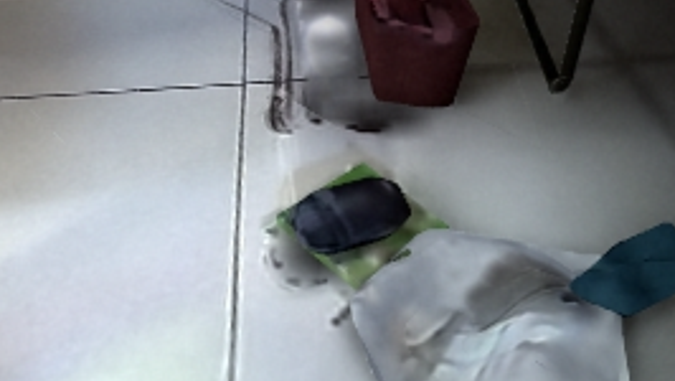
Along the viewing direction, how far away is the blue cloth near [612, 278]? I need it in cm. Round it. Approx. 47 cm
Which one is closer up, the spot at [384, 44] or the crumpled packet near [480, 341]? The crumpled packet near [480, 341]
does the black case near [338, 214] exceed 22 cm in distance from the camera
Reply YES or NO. YES
